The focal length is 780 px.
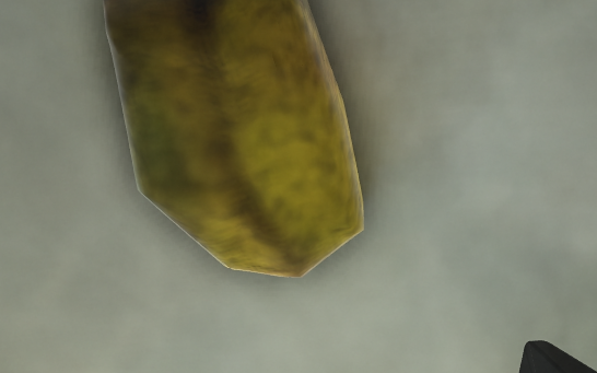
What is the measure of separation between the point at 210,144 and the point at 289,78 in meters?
0.019

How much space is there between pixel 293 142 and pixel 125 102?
32mm

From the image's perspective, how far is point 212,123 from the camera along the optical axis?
0.141 m

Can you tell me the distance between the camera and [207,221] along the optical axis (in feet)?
0.491

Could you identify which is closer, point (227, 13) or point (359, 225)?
point (227, 13)

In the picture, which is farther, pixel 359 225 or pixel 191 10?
pixel 359 225

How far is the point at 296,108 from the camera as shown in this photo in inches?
5.50

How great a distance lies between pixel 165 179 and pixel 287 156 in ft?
0.075

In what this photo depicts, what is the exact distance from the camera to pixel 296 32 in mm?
136

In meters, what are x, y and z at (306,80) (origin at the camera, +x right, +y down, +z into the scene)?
(0.001, -0.019, 0.139)

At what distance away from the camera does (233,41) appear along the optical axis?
13.4 centimetres

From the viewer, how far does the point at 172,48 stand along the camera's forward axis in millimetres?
133

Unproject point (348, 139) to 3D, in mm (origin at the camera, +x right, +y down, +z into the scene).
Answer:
(10, -9, 155)

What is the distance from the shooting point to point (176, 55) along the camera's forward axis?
5.28 inches

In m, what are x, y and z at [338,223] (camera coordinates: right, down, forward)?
(0.008, 0.007, 0.153)

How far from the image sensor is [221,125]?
0.464 ft

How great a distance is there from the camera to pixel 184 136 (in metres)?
0.142

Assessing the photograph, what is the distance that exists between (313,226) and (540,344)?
0.178 ft

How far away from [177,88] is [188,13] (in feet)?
0.042
